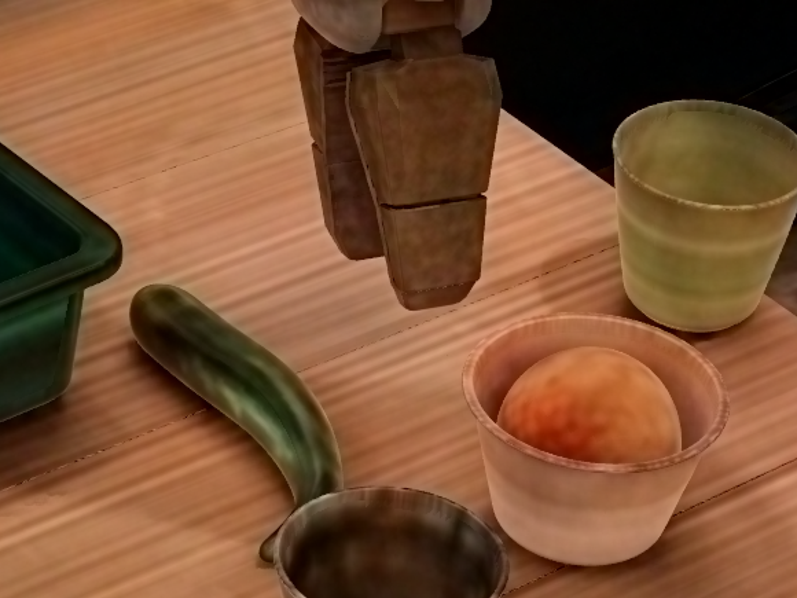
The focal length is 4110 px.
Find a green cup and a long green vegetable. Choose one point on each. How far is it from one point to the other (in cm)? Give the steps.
Green cup: pixel (678, 172), depth ≈ 165.2 cm
Long green vegetable: pixel (274, 417), depth ≈ 152.6 cm
Offset in the image plane ≈ 18.6 cm
Depth offset = 165.2 − 152.6 = 12.6 cm
Total distance = √(offset in the image plane² + depth offset²) = √(18.6² + 12.6²) = 22.5 cm
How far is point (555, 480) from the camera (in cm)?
146.5
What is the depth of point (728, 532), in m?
1.528
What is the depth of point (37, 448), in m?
1.533
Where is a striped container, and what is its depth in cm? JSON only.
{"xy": [393, 571], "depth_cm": 142.1}
